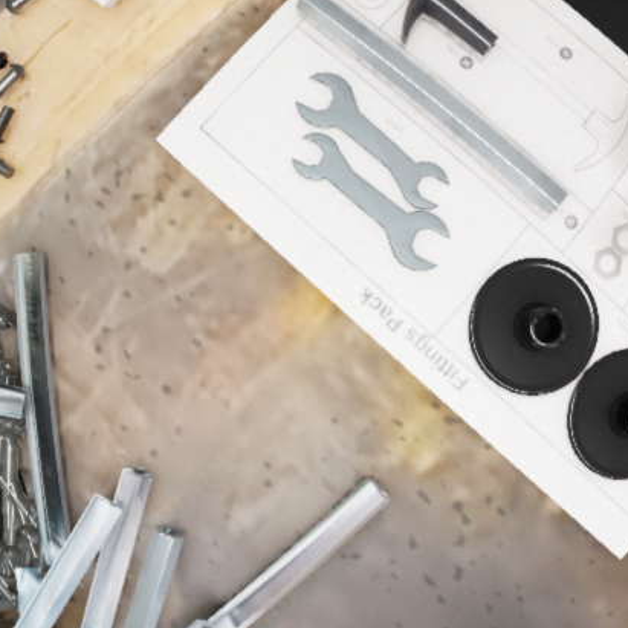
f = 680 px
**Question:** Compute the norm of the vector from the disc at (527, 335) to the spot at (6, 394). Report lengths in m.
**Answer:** 0.281 meters

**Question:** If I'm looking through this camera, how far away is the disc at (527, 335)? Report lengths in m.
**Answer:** 0.343 meters

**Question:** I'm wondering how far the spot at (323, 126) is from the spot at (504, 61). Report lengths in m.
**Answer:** 0.114 meters

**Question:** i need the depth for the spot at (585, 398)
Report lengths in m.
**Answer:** 0.359 meters

